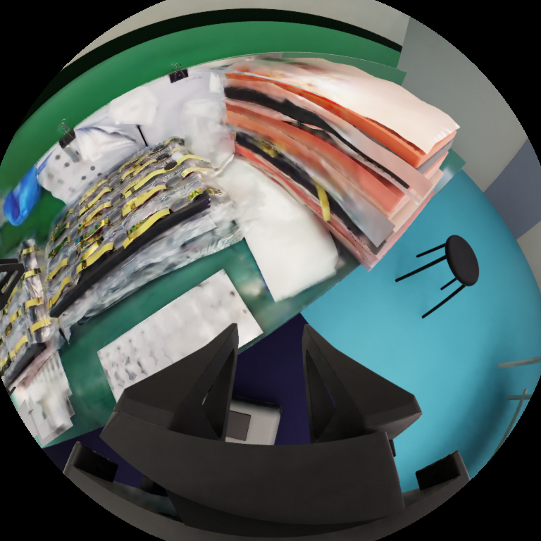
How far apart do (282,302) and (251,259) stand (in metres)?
0.119

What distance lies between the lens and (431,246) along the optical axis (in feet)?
4.294

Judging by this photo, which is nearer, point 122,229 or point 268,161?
point 122,229

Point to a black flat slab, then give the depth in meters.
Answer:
[300, 109], 0.255 meters

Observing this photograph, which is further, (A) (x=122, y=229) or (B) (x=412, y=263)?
(B) (x=412, y=263)

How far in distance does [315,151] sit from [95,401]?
779 mm

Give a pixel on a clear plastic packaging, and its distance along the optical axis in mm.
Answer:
(148, 208), 351 mm

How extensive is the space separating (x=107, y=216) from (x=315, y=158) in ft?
1.565

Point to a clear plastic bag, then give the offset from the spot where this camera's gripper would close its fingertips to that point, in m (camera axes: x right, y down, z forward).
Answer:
(123, 280), offset (-0.302, -0.015, 0.222)

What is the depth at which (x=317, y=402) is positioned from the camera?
3.17 inches

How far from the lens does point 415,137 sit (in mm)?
170

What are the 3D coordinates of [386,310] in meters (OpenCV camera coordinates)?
(0.748, 0.257, 1.125)

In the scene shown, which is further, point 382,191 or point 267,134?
point 267,134

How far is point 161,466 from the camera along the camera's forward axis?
2.3cm

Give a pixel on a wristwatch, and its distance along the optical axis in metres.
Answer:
(169, 168), 0.396 metres

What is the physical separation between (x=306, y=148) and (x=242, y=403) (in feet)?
3.302

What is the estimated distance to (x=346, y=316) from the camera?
3.670 feet

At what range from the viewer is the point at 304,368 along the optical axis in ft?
0.326

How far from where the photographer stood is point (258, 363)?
3.341 feet

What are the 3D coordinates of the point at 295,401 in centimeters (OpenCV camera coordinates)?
(13.8, 72.3, 93.1)

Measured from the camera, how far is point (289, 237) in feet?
1.505
